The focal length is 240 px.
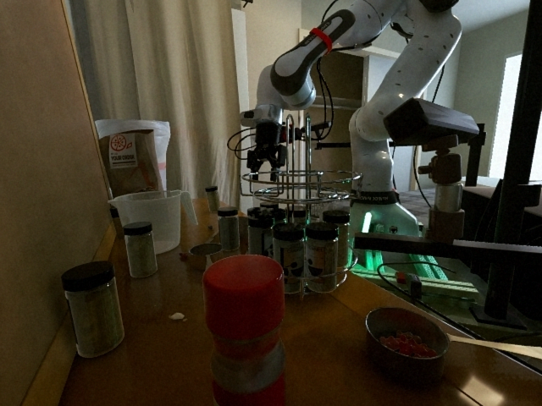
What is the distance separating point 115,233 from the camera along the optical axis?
0.643m

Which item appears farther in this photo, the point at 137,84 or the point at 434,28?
the point at 137,84

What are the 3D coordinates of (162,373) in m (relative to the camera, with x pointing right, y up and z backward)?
(-0.105, -0.164, -0.234)

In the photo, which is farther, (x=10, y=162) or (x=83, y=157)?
(x=83, y=157)

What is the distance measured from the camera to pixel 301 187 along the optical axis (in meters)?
0.440

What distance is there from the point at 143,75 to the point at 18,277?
148.9 cm

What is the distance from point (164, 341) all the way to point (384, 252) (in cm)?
67.1

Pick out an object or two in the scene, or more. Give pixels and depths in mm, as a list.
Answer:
- red lidded spice container [264, 377]: 152 mm
- metal container [388, 364]: 220 mm
- spice jar [89, 308]: 244 mm
- clear measuring jug [167, 213]: 508 mm
- metal spice rack [293, 200]: 330 mm

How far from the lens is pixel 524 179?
38.6cm

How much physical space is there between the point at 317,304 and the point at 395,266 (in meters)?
0.427

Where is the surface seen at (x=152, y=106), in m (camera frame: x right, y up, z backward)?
(-0.684, 0.556, -1.408)

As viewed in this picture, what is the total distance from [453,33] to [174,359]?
2.845 ft

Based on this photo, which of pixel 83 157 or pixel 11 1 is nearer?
pixel 11 1

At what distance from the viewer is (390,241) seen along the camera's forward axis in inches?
11.71

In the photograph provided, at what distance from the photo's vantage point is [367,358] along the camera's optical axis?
24.5 cm

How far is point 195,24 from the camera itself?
148.1 cm

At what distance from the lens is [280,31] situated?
1885mm

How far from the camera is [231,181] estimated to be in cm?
173.5
